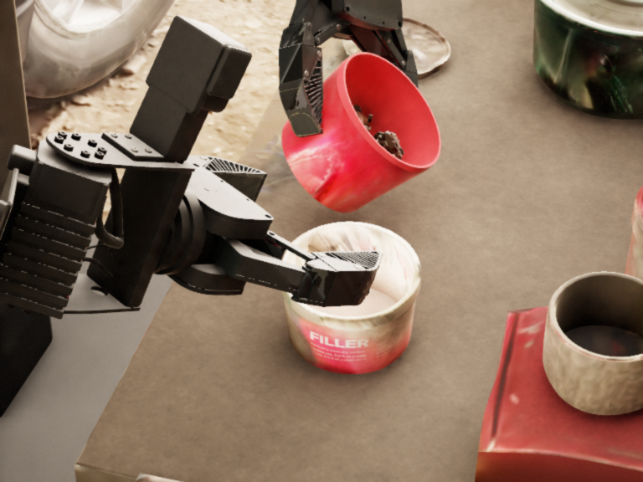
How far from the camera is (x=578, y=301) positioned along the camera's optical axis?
1.03 m

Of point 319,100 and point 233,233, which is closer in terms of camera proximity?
point 233,233

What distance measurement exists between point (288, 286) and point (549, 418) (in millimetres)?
192

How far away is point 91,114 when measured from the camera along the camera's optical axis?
2.57 metres

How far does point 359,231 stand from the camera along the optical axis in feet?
3.98

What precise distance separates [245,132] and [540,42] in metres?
1.13

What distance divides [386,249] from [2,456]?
60.9 centimetres

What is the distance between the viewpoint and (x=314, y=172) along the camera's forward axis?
1.27 m

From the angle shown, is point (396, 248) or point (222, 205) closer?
point (222, 205)

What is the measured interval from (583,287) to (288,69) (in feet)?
1.12

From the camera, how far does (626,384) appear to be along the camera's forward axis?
3.199 feet

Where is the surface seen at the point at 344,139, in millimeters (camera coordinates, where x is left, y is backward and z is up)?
(-18, -1238, 80)

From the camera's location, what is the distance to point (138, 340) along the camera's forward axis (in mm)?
1772

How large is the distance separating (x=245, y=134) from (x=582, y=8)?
1.18m

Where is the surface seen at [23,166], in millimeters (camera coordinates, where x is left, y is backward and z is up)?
(161, -852, 40)

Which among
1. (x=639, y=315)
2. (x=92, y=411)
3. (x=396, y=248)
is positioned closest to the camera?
(x=639, y=315)

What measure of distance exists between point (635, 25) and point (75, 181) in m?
0.70

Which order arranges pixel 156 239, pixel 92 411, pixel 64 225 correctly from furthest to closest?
pixel 92 411 → pixel 156 239 → pixel 64 225

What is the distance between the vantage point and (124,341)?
5.810 feet

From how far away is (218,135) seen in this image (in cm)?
253.6

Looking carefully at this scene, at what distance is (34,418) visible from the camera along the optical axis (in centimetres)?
167.8

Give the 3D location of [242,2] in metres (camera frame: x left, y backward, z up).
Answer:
(0.143, -2.852, 0.432)
